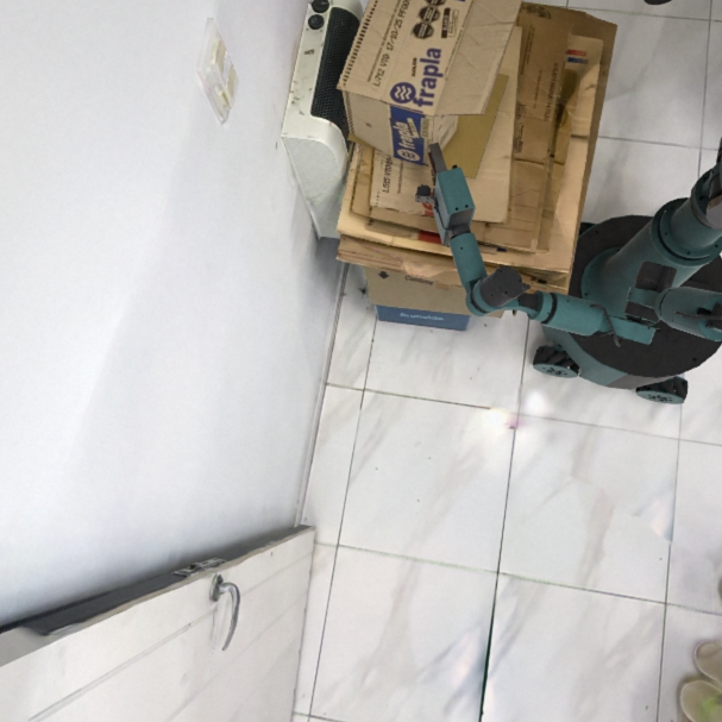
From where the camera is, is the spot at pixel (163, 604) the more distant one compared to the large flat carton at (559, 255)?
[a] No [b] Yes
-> [a] No
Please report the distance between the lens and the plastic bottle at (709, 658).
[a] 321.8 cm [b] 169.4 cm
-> [b] 169.4 cm
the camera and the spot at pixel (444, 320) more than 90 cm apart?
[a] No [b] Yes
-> [b] Yes
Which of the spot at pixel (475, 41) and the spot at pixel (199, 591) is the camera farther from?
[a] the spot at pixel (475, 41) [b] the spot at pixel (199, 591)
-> [a] the spot at pixel (475, 41)
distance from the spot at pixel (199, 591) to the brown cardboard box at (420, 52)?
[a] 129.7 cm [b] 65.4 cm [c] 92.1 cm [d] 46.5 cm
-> [c] 92.1 cm
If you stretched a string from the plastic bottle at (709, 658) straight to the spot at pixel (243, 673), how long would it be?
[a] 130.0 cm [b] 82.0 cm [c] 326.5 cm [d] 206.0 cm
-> [a] 130.0 cm
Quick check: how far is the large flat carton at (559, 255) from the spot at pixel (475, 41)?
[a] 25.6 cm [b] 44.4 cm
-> [b] 44.4 cm
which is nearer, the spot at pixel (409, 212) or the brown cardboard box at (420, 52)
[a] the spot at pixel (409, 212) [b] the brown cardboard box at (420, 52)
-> [b] the brown cardboard box at (420, 52)
